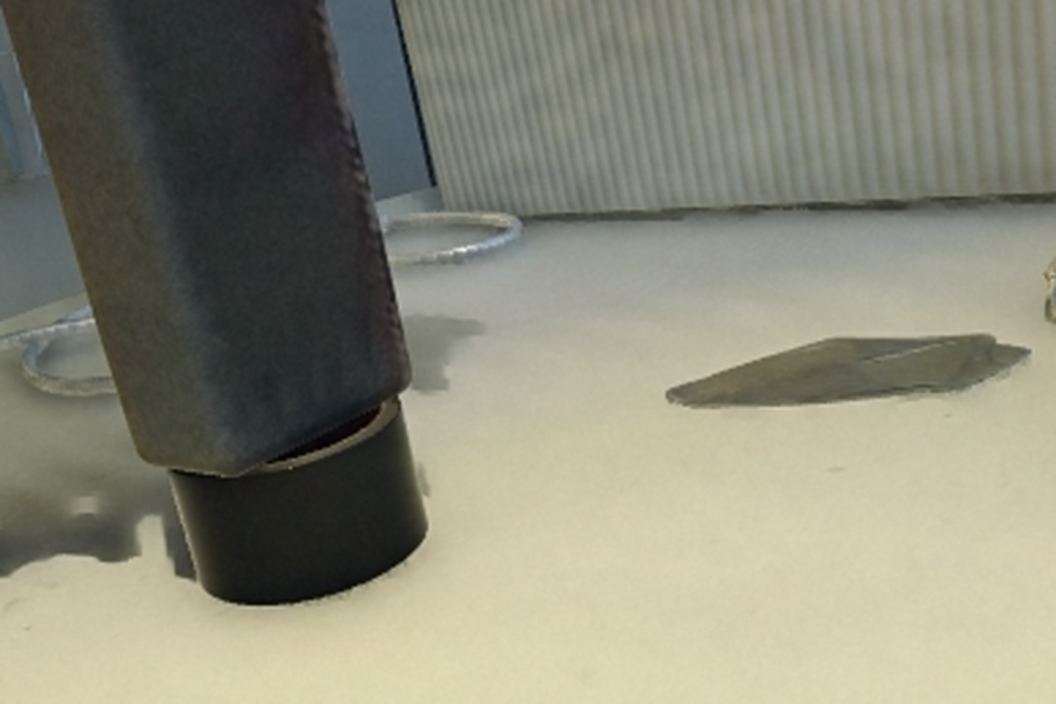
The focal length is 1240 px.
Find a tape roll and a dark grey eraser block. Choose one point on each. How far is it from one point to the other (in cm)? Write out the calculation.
Tape roll: pixel (361, 506), depth ≈ 21.9 cm
Dark grey eraser block: pixel (208, 34), depth ≈ 20.2 cm
Difference across the image ≈ 8.2 cm
Depth difference = 21.9 - 20.2 = 1.7 cm
Distance = sqrt(difference across the image^2 + depth difference^2) = sqrt(8.2^2 + 1.7^2) = 8.4 cm
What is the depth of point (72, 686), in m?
0.211
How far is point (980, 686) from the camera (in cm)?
15.6
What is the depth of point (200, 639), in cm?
21.7
